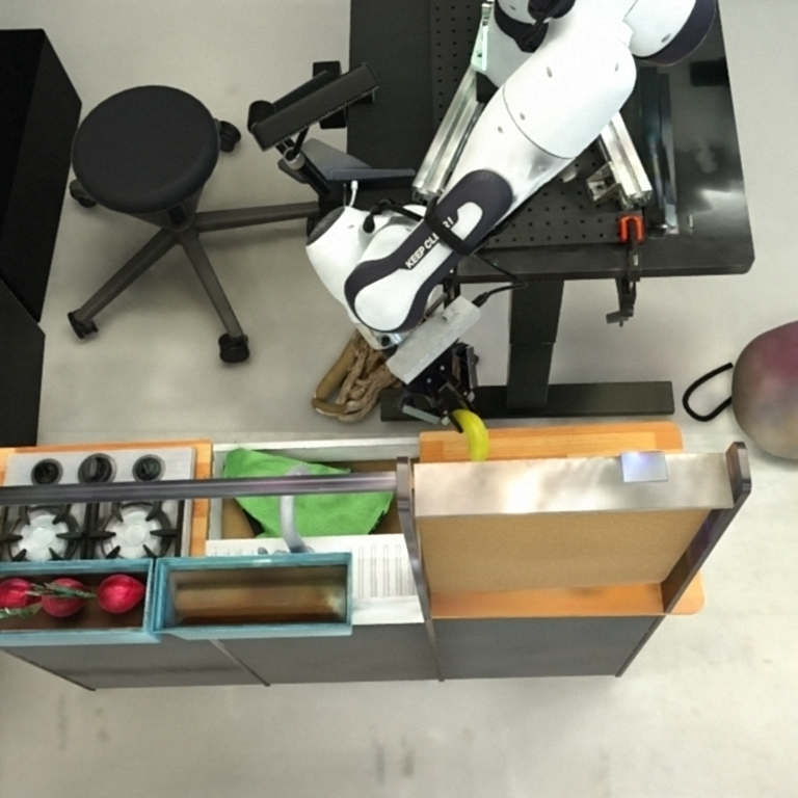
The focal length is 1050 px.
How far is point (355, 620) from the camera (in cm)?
150.4
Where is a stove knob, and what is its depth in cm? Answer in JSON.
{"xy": [98, 469], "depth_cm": 159.1}
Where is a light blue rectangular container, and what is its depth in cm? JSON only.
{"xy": [182, 591], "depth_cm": 142.8}
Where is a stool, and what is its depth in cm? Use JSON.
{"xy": [136, 134], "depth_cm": 208.5}
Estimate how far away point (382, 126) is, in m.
1.665
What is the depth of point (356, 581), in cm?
152.3
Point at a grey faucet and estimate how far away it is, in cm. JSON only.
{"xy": [286, 515], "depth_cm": 134.9}
